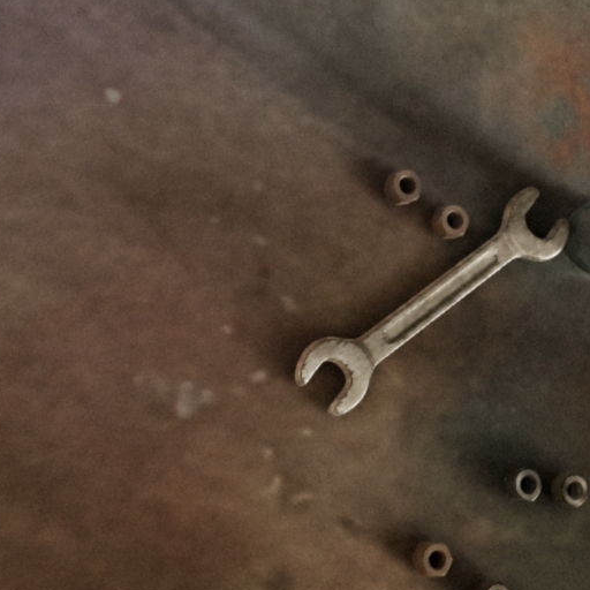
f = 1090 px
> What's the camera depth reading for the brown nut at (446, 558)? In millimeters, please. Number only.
478
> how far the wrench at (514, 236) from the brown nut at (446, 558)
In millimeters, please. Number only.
153
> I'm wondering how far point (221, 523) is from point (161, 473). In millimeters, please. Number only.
33
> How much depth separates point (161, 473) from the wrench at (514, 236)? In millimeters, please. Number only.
74
